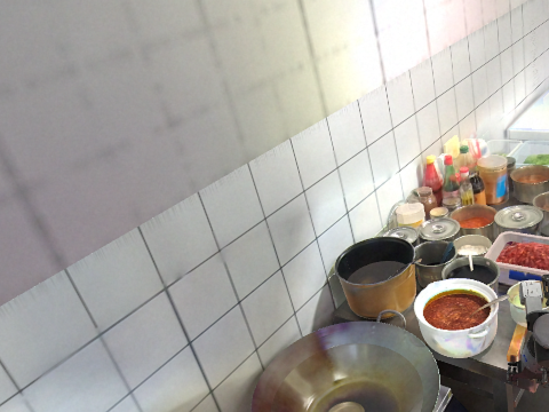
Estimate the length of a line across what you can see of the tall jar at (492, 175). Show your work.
Physical size ~ 17.9 cm
Edge pixels: (492, 155), (493, 204)
Size in the image = sqrt((493 - 492)**2 + (204 - 155)**2) = 49 px
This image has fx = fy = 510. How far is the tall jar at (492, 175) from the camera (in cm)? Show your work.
Distance from the camera = focal length * physical size / size in the image = 510 * 17.9 / 49 = 186.3 cm
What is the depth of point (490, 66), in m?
2.21
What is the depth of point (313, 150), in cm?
137.7
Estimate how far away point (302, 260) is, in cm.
139.6
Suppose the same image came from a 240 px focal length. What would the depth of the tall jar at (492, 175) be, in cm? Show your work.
Distance from the camera = focal length * physical size / size in the image = 240 * 17.9 / 49 = 87.7 cm
